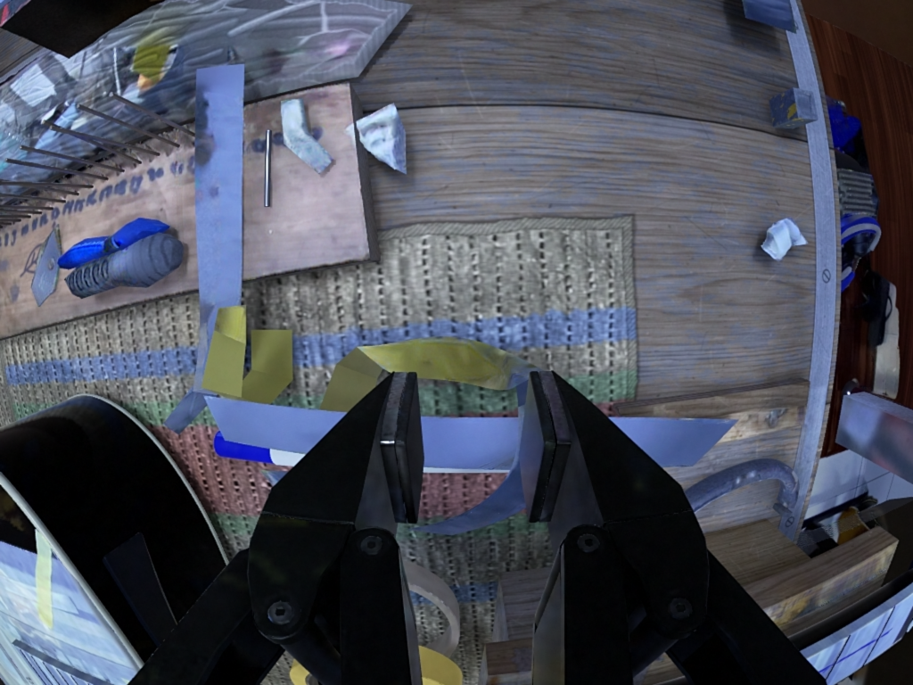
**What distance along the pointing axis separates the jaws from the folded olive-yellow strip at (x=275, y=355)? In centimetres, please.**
7.7 cm along the approach axis.

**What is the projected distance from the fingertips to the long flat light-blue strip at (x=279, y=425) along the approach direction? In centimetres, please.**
The long flat light-blue strip at (x=279, y=425) is 3.5 cm ahead.

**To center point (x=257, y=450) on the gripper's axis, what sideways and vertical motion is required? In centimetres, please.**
Aligning the claw with point (x=257, y=450) in gripper coordinates takes 9.1 cm left and 6.5 cm down.

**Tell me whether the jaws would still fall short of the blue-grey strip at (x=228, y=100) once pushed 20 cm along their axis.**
Nope.

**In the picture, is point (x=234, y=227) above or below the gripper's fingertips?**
Point (x=234, y=227) appears above the gripper's fingertips in the picture.

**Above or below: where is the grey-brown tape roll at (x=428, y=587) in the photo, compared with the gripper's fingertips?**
In the photo, the grey-brown tape roll at (x=428, y=587) is below the gripper's fingertips.

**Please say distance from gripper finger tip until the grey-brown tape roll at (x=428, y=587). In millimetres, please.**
I'd put it at 136 mm.

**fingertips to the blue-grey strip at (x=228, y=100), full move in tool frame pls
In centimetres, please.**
In the end effector's frame, the offset from the fingertips to the blue-grey strip at (x=228, y=100) is 9.4 cm left, 7.6 cm up and 9.4 cm forward.

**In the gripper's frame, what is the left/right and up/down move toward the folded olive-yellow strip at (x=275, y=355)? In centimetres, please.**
In the tool frame, pointing the fingers straight at the folded olive-yellow strip at (x=275, y=355) calls for a shift of 8.3 cm left and 3.3 cm down.

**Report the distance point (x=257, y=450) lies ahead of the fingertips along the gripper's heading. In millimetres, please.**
Around 50 mm forward.

